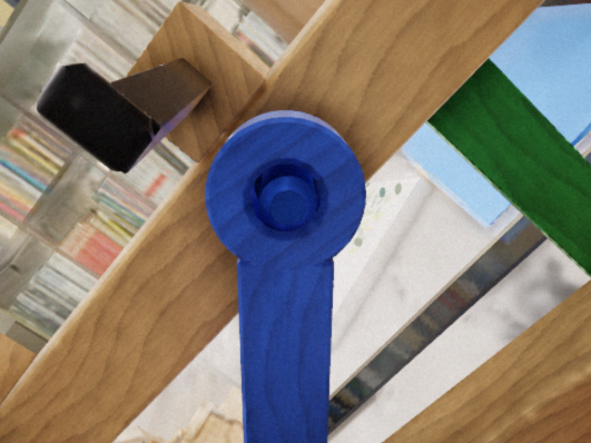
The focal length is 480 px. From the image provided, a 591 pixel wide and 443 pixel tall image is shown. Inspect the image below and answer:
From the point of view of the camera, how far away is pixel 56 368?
0.314ft

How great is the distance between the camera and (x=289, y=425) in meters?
0.077

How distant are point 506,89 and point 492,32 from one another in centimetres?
2.6

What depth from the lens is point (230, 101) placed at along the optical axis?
7.7cm

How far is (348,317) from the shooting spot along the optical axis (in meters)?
0.515

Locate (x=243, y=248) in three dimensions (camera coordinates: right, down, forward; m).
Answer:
(-0.007, 0.004, 0.067)

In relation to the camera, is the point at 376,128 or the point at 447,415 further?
the point at 447,415

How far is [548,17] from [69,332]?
639mm

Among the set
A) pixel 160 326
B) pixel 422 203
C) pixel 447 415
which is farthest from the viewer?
pixel 422 203

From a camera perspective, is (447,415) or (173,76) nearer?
(173,76)

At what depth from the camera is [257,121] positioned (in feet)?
0.205

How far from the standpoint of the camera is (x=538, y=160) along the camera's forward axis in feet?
0.338

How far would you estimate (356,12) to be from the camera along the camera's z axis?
0.073 metres

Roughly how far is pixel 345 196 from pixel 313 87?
2.1cm

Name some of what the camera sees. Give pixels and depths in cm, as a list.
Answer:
- blue brace (268, 292): 6.9 cm

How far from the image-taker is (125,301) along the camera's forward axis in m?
0.090

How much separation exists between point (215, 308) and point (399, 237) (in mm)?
473

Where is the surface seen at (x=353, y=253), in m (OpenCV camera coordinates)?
(0.068, 0.038, 0.571)
